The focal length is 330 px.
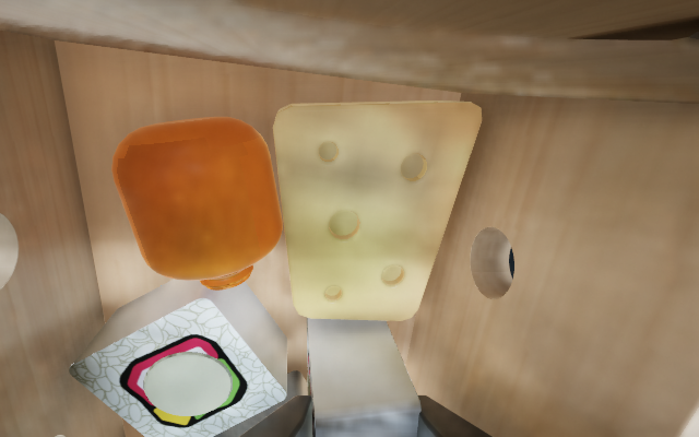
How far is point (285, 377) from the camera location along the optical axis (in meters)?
0.09

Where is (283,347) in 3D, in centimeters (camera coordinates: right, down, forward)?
(-2.0, 3.9, 9.8)

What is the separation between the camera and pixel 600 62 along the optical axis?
1.8 cm

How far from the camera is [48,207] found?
0.226 ft

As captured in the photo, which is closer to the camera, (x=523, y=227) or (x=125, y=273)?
(x=523, y=227)

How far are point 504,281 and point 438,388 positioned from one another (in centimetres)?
3.8

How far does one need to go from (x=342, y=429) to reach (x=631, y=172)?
63 millimetres

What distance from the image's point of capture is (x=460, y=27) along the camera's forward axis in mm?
69

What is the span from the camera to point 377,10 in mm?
63

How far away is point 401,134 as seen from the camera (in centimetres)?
6.9

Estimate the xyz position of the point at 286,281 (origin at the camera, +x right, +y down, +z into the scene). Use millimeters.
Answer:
(-19, 19, 98)

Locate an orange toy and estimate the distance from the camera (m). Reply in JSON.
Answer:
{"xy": [212, 211], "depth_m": 0.058}

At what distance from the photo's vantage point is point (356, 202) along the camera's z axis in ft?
0.24

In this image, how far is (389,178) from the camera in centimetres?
7.2

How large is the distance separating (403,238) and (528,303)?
29mm

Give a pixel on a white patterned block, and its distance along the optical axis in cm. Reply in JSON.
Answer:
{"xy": [172, 369], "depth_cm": 7.7}
